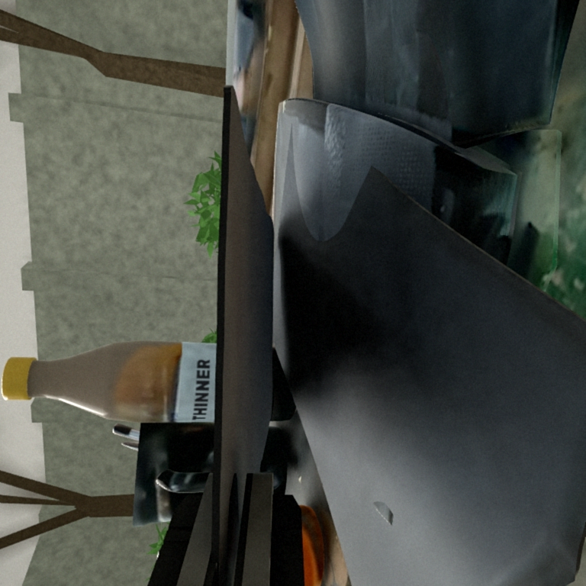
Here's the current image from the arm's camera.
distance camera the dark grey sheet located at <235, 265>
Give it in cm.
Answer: Approx. 11.2 centimetres
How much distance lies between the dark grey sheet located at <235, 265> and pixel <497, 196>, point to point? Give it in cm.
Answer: Approx. 8.2 centimetres
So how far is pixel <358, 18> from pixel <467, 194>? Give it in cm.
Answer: Approx. 12.7 centimetres
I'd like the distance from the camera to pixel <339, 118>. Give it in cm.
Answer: Approx. 19.0 centimetres
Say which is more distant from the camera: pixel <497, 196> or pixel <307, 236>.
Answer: Pixel <307, 236>
